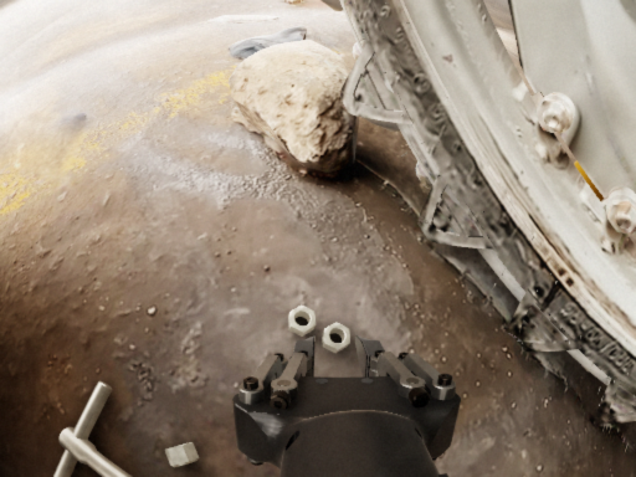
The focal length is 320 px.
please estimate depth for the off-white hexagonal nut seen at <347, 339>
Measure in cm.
23.2 centimetres or so.
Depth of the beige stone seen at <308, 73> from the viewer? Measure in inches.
Its depth is about 12.2 inches.
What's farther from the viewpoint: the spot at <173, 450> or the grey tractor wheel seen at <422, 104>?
The grey tractor wheel seen at <422, 104> is the more distant one.
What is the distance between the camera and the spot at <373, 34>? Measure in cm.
It's about 21.5 centimetres away.
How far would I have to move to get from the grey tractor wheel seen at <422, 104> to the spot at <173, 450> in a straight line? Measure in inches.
About 12.2 inches apart.
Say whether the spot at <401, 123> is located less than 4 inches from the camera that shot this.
No.
